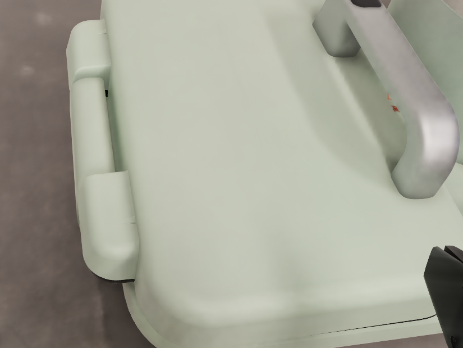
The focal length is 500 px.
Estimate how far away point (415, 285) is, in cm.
22.3
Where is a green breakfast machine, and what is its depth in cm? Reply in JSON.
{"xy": [225, 145], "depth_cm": 25.5}
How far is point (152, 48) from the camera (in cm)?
29.3
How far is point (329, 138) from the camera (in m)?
0.27
